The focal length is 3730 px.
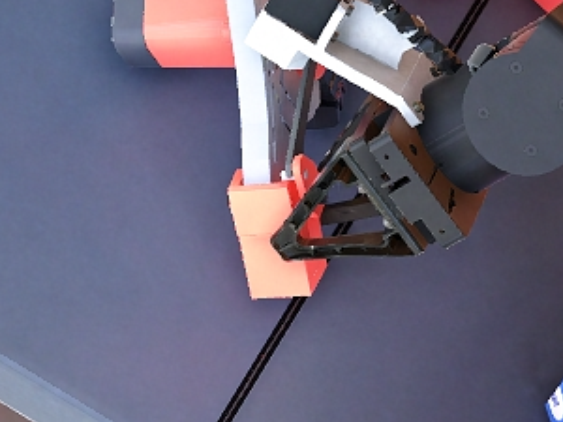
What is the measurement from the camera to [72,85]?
1876mm

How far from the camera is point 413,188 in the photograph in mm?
1732

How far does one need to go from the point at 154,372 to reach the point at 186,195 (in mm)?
102

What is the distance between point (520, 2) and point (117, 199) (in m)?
0.262

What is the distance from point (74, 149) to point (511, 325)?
0.237 metres

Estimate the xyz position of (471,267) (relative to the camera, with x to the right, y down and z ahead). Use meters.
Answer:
(0.096, 0.028, 1.883)

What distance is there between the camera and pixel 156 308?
1825 mm

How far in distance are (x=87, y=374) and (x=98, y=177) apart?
0.363 ft

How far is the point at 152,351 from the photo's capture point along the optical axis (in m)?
1.813

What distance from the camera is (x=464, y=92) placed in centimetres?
173.9

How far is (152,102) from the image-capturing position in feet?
6.177

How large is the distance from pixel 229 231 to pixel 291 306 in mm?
49

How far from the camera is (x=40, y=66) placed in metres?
1.876

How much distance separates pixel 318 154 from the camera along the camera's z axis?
74.51 inches

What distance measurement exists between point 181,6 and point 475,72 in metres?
0.246

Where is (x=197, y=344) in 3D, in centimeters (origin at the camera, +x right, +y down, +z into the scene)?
(-4.1, 6.5, 182.1)

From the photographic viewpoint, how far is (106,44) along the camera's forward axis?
1893mm

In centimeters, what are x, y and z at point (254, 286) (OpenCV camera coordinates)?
(-1.3, 3.7, 181.9)
